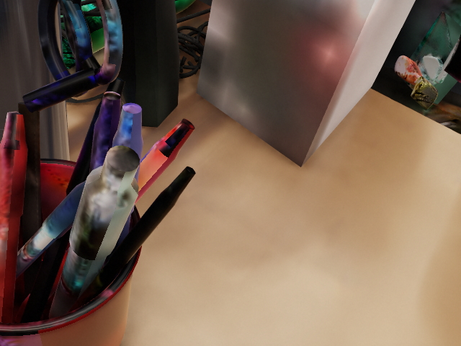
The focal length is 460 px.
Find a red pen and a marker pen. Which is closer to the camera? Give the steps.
Red pen: at (169, 145), depth ≈ 18.5 cm
Marker pen: at (106, 181), depth ≈ 14.6 cm
Depths: 14.6 < 18.5
Closer: marker pen
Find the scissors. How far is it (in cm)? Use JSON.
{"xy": [73, 13], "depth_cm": 18.9}
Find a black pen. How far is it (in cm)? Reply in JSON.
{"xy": [144, 226], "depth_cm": 17.8}
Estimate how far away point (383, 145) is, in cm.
41.0
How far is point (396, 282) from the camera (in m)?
0.309
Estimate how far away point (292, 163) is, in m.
0.370
